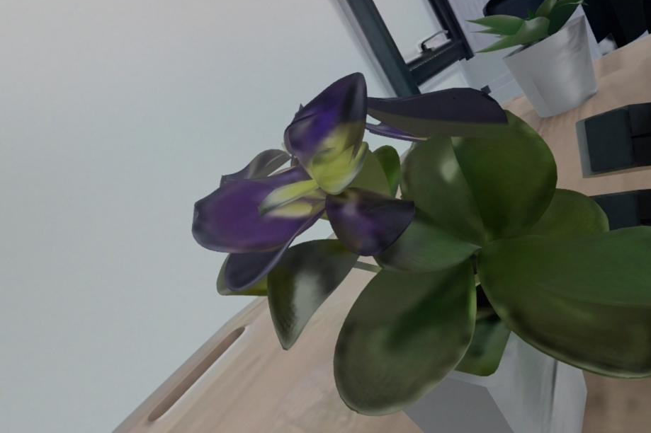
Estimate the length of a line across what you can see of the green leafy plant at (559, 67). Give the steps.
Physical span ≈ 13.2 cm
Opposite edges: (536, 10), (576, 106)
Span in the image = √((576 − 536)² + (106 − 10)²) = 104 px
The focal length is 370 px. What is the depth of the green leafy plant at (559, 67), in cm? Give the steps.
Distance = focal length × physical span ÷ span in the image = 370 × 13.2 ÷ 104 = 47.0 cm
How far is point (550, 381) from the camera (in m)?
0.114
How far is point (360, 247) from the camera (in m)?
0.064
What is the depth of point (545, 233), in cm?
10.1
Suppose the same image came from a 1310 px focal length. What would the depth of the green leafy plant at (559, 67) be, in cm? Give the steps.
Distance = focal length × physical span ÷ span in the image = 1310 × 13.2 ÷ 104 = 166.3 cm
